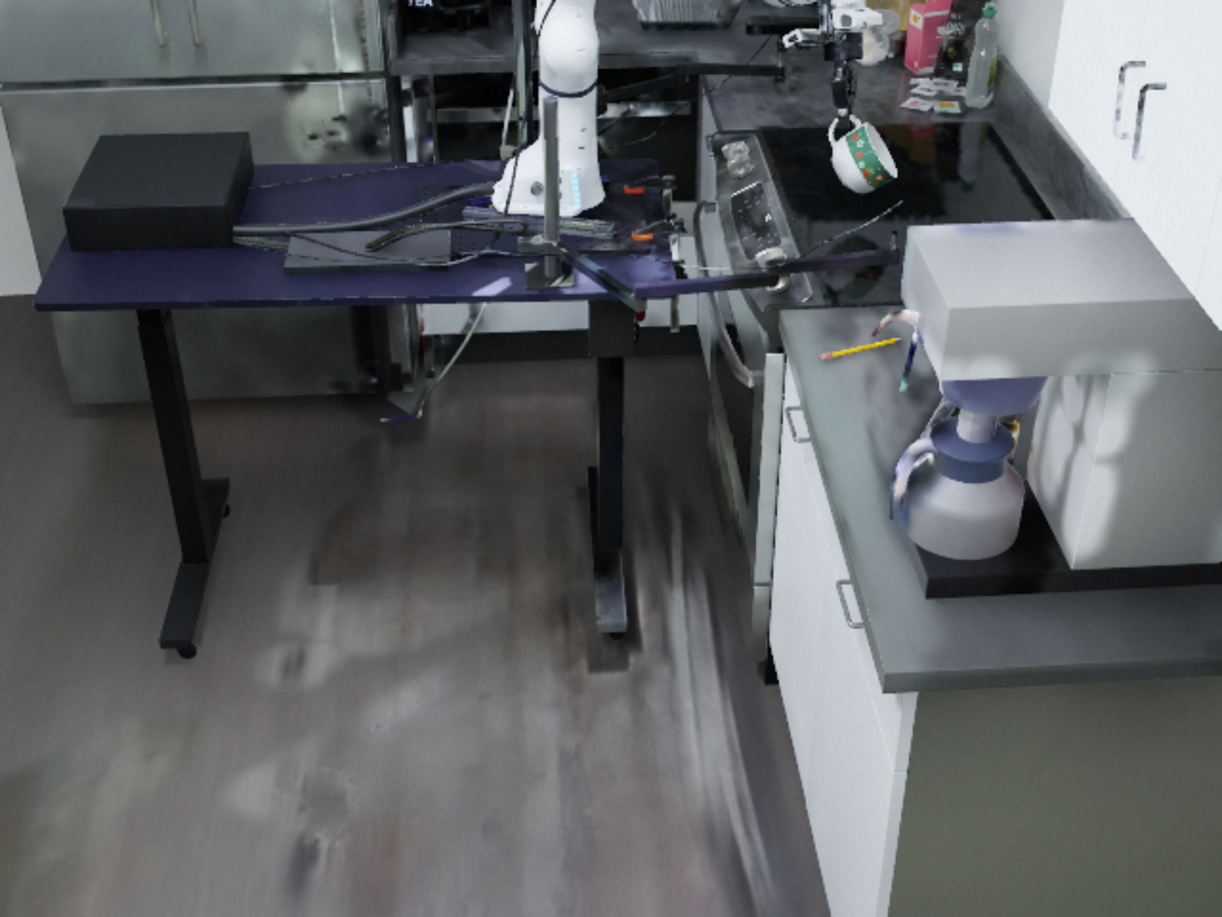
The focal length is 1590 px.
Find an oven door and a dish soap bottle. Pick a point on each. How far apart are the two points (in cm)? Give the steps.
Oven door: pixel (732, 356), depth ~ 299.0 cm
Dish soap bottle: pixel (986, 50), depth ~ 351.8 cm
Offset across the image ~ 93.2 cm
Depth offset = 351.8 - 299.0 = 52.8 cm
Distance = sqrt(offset across the image**2 + depth offset**2) = sqrt(93.2**2 + 52.8**2) = 107.1 cm
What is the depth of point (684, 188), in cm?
421.4
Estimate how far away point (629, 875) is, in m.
2.947
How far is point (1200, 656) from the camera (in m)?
2.066
